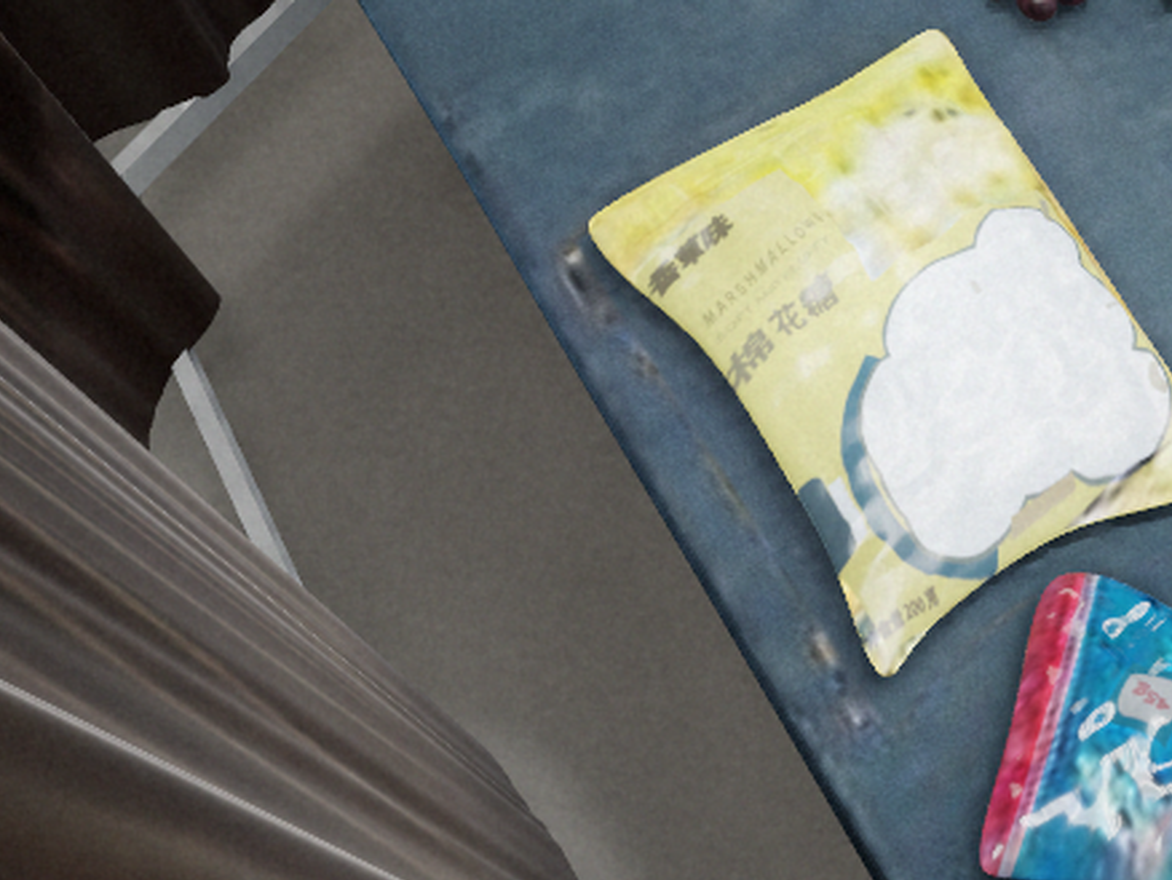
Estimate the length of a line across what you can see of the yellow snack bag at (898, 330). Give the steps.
Physical size ≈ 22.3 cm
Endpoints: (762, 123), (1040, 545)
Apparent size = √((1040 - 762)² + (545 - 123)²) = 505 px
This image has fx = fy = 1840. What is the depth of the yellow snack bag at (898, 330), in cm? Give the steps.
Distance from the camera = focal length × physical size / apparent size = 1840 × 22.3 / 505 = 81.3 cm
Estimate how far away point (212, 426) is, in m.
1.478
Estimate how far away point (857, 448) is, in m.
0.748
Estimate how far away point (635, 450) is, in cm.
79.6
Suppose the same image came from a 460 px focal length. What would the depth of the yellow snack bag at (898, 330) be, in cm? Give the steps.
Distance from the camera = focal length × physical size / apparent size = 460 × 22.3 / 505 = 20.3 cm
